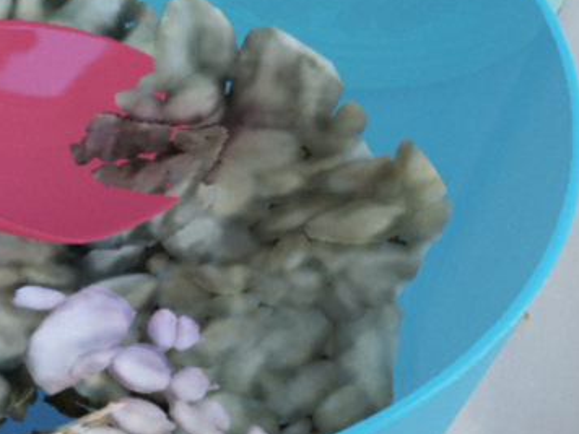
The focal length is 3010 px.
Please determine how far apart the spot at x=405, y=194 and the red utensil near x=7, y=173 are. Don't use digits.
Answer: Two inches
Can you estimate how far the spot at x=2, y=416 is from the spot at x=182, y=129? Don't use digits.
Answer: Two inches
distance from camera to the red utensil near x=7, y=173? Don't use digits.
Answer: Thirteen inches
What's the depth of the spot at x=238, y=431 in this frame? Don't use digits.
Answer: Thirteen inches
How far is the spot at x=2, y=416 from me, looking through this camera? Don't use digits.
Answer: Thirteen inches
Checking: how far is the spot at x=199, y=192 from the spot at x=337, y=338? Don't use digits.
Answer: One inch
